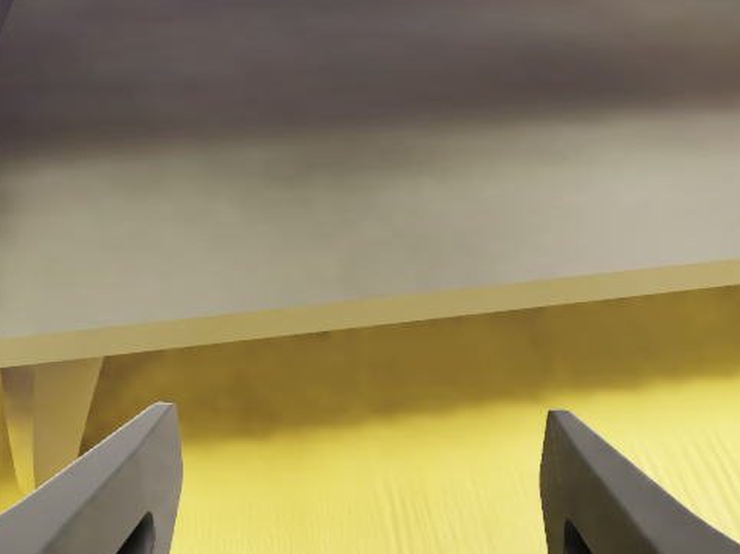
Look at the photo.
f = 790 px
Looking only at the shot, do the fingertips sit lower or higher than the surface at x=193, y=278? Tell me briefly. In the shot, the fingertips appear lower than the surface at x=193, y=278.
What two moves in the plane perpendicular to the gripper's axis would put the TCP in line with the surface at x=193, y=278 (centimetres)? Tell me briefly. It's 5.9 centimetres left and 5.5 centimetres down.
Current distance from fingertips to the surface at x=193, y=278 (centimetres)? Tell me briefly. Looks like 15.8 centimetres.
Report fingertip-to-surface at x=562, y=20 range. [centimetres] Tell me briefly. About 31.4 centimetres.
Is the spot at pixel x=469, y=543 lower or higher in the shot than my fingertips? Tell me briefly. In the shot, the spot at pixel x=469, y=543 appears lower than the fingertips.
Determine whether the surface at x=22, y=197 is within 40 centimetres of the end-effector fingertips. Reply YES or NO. YES
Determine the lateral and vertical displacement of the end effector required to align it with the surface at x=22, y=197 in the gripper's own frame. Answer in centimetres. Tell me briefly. Move the gripper 12.9 centimetres left and 4.3 centimetres down.
